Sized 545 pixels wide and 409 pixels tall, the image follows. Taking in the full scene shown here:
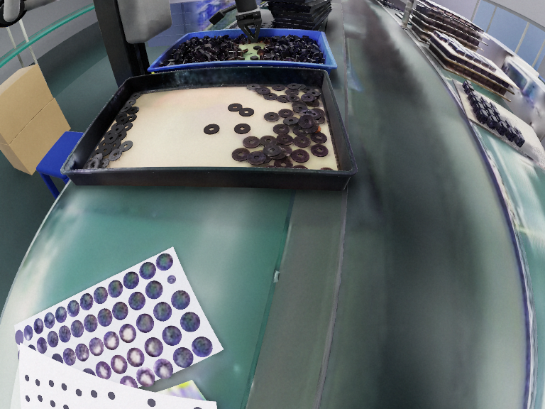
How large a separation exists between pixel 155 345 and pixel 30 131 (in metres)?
2.05

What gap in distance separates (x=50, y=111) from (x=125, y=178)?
6.368 ft

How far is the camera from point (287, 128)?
1.395 feet

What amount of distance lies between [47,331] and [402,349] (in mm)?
463

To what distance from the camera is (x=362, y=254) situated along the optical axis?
310 mm

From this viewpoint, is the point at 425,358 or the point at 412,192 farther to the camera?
the point at 412,192

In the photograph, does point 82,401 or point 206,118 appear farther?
point 206,118

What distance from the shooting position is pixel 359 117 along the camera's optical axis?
0.48 meters

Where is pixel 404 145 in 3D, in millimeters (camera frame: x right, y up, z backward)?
(260, 116, -441)

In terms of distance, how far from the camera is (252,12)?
520 millimetres

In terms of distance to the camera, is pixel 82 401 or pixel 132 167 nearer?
pixel 82 401

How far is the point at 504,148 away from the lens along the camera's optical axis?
0.49 metres

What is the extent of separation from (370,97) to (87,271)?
659mm

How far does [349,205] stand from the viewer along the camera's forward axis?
0.35 m

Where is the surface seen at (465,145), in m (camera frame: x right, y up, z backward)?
(0.468, 0.143, -0.470)

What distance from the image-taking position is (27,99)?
42.23 inches

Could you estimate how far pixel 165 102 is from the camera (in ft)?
1.58
